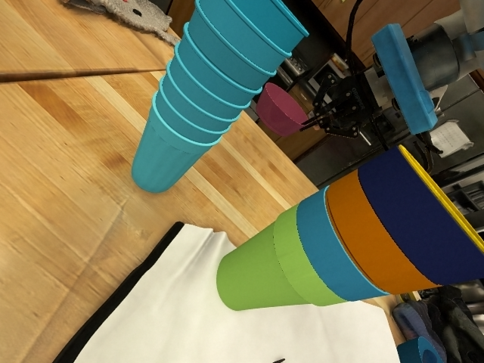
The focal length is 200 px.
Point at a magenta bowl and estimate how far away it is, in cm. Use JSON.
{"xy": [289, 122], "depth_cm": 38.6}
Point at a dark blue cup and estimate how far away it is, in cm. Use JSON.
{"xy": [384, 182], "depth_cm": 11.9}
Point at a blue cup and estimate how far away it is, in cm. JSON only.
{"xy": [325, 261], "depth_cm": 13.7}
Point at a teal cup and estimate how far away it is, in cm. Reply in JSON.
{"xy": [215, 107], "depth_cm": 16.1}
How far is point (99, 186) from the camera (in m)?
0.229
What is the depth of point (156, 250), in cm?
22.3
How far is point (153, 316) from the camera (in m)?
0.195
